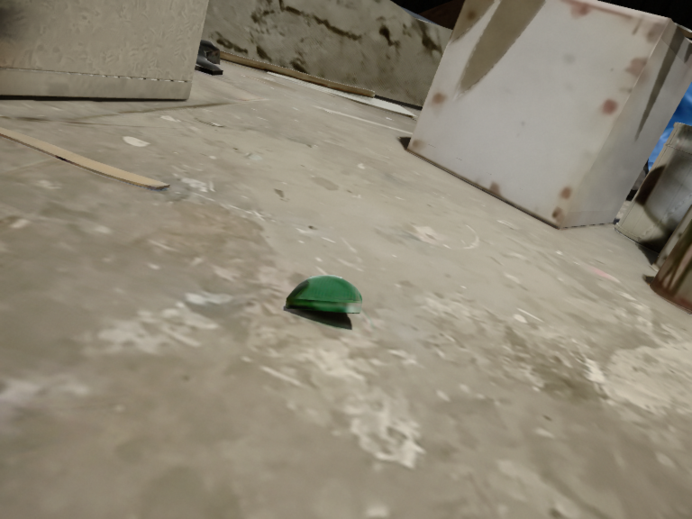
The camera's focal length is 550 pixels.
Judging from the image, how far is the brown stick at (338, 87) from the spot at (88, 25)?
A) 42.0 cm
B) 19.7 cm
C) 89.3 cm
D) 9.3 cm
C
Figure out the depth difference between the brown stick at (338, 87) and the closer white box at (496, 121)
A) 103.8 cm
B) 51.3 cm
B
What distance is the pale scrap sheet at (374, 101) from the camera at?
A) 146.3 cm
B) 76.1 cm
A
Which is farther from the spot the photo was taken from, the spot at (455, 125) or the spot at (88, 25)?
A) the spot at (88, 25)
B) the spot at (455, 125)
B
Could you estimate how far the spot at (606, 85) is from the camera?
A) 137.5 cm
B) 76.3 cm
B
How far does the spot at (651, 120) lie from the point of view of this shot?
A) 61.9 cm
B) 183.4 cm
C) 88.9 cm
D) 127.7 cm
C
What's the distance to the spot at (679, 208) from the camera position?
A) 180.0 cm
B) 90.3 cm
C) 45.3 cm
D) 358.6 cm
B
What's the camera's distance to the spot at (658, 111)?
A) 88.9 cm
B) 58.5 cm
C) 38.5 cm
A
